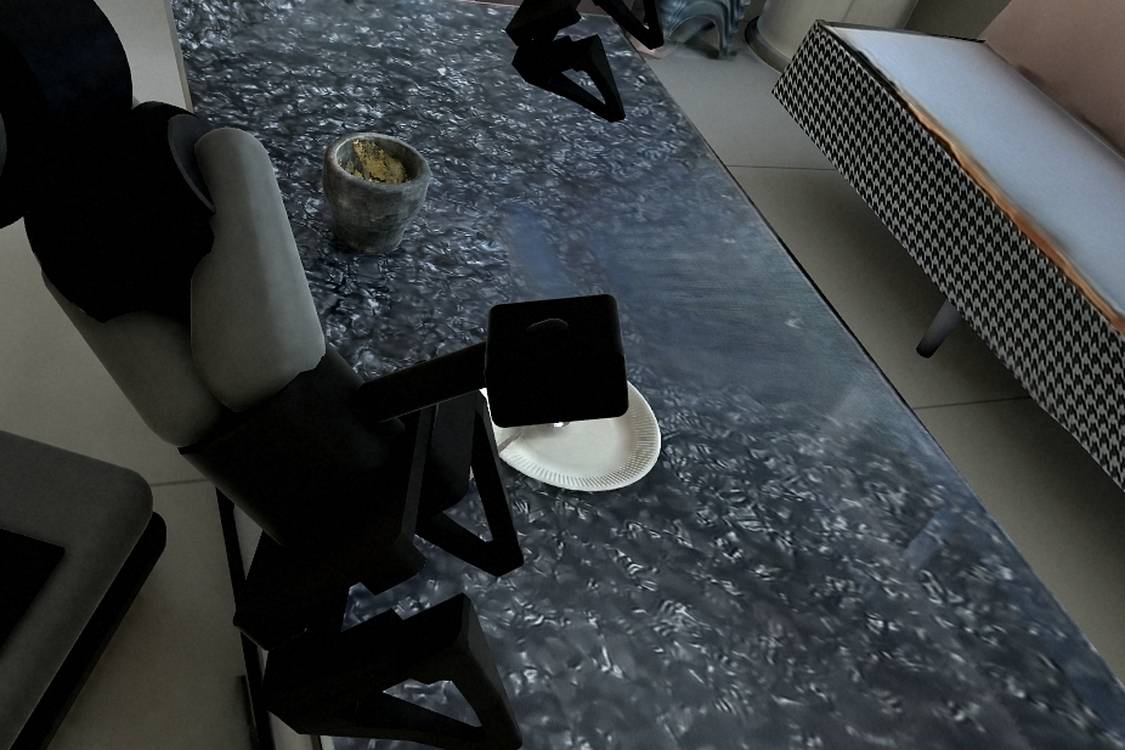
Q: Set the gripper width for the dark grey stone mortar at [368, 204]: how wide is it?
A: 104 millimeters.
